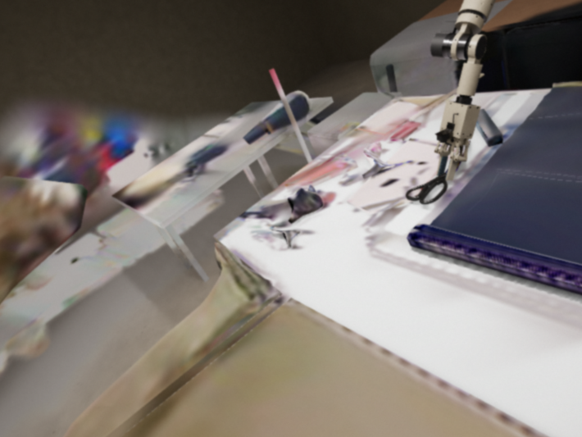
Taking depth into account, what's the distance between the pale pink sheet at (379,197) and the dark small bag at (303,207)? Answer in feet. approx 0.8 ft
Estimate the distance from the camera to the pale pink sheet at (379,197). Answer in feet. Looks like 3.7 ft.
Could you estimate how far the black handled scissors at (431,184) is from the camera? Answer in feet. The depth is 3.5 ft.
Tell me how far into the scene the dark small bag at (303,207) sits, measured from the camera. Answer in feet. 4.0 ft, roughly.
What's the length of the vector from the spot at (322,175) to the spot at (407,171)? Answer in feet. Somewhere around 1.0 ft.
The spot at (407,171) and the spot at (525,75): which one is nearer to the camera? The spot at (407,171) is nearer.
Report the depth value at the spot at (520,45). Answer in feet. 6.5 ft or so.
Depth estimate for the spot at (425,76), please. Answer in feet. Estimated at 7.7 ft.
